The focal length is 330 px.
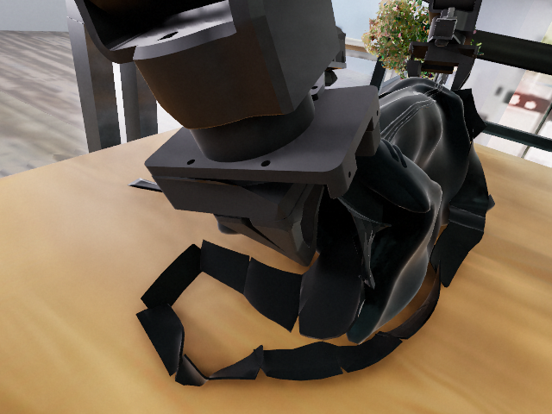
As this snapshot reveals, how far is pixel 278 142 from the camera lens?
13.3 centimetres

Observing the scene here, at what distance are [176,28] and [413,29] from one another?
0.812 meters

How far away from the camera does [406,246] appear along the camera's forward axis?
0.752 feet

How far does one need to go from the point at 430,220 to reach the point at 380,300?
0.071m

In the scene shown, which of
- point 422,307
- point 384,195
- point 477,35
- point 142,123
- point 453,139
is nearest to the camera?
point 384,195

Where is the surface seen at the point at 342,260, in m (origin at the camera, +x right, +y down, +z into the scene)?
(0.042, 0.033, 0.201)

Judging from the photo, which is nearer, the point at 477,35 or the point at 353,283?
the point at 353,283

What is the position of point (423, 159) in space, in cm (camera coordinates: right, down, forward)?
(16.0, -5.2, 34.9)

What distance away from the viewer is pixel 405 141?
0.923 feet

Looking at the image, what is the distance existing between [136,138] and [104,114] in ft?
0.367

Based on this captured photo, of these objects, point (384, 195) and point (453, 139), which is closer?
point (384, 195)

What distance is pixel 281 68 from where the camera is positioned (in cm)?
10.1

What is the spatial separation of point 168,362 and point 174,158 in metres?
0.170

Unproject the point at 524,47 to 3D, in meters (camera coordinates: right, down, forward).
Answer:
(0.673, -0.433, 0.854)

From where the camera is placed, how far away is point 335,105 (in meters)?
0.147

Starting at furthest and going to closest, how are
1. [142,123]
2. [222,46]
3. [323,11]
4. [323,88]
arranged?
[142,123]
[323,88]
[323,11]
[222,46]

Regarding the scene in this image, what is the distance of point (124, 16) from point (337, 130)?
90mm

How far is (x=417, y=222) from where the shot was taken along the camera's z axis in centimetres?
21.9

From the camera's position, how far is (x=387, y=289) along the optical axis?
0.243 meters

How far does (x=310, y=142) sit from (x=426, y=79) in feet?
1.529

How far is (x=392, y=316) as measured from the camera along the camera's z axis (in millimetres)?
290

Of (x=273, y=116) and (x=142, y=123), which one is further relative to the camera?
(x=142, y=123)

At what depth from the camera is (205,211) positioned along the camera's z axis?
165mm
